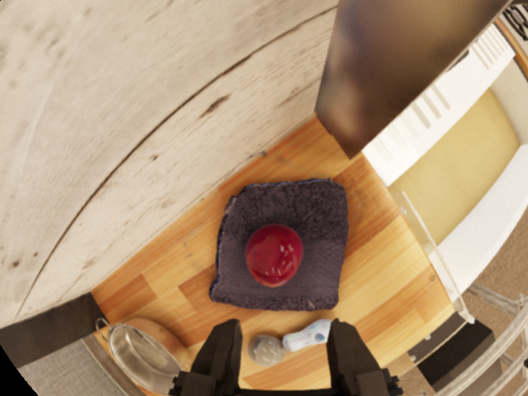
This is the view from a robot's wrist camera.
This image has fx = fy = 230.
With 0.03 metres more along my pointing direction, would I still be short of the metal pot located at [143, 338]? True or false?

True

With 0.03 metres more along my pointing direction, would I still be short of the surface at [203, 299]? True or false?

True

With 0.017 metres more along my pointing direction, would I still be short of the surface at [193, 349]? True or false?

True

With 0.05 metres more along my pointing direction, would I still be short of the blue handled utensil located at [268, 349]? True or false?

False

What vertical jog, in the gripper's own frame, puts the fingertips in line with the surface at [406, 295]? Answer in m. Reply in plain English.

The up/down offset of the surface at [406, 295] from the tool axis, in gripper coordinates, is 0.041 metres down.

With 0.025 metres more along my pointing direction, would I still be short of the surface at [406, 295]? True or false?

True

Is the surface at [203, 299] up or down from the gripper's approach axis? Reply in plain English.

In the gripper's own frame, pointing straight at the surface at [203, 299] requires the gripper to move down.

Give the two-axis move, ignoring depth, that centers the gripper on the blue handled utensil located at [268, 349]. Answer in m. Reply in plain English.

The lateral and vertical move bringing the gripper in line with the blue handled utensil located at [268, 349] is 0.013 metres to the left and 0.073 metres down.

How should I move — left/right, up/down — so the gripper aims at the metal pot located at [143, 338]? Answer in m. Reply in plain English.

The sideways and vertical offset from the gripper's axis to the metal pot located at [143, 338] is 0.154 metres to the left and 0.111 metres down.

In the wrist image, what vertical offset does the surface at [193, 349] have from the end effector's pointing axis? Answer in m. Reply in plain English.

In the gripper's frame, the surface at [193, 349] sits relative to its pointing line, up or down, at 0.106 metres down.

